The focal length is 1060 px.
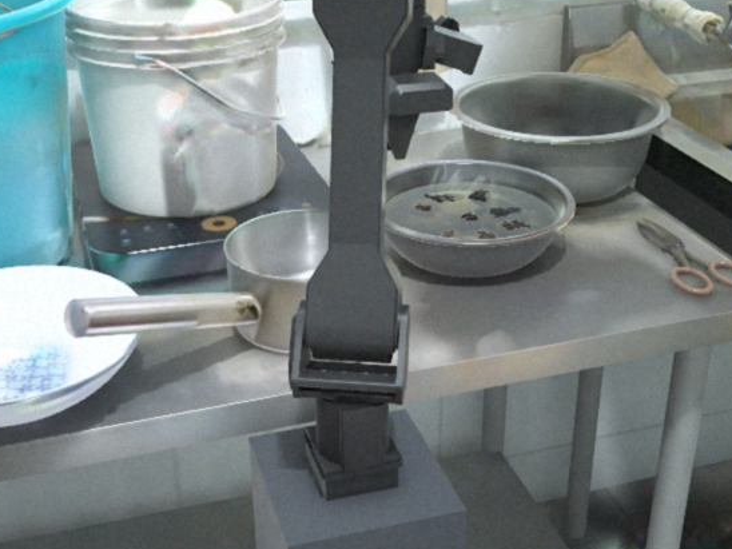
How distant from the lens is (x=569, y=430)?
6.273 ft

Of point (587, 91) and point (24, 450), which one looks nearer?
point (24, 450)

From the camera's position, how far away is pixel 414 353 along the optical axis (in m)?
1.01

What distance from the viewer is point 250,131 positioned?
116.4cm

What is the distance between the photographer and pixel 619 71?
1518 mm

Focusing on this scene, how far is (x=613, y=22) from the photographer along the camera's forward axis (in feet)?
5.07

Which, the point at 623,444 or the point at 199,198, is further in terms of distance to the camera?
the point at 623,444

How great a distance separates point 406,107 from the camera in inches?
38.34

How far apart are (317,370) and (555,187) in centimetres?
50.8

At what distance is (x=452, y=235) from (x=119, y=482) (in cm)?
79.6

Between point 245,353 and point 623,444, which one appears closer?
point 245,353

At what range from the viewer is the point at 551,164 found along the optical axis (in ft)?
4.12

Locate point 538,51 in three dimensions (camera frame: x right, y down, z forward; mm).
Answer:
(253, -327, 1554)

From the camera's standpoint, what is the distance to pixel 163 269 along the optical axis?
1.12 meters

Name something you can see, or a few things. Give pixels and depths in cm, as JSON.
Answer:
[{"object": "white pipe", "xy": [669, 14], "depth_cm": 146.8}, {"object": "steel pot", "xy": [274, 247], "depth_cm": 110.0}, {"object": "white plastic bucket", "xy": [163, 122], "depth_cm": 111.4}, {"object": "scissors", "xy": [663, 243], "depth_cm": 119.9}]

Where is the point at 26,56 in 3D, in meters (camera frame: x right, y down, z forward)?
(-0.330, -0.212, 1.011)

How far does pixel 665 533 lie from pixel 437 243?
0.47 metres

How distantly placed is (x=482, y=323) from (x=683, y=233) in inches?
12.84
